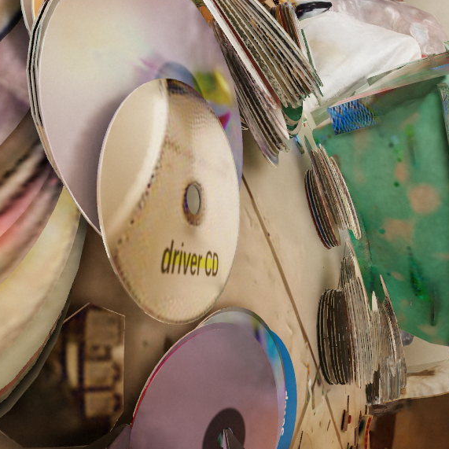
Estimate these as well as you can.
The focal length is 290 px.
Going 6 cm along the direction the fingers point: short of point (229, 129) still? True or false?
False
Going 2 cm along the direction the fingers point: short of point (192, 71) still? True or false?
False
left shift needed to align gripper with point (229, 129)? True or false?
False
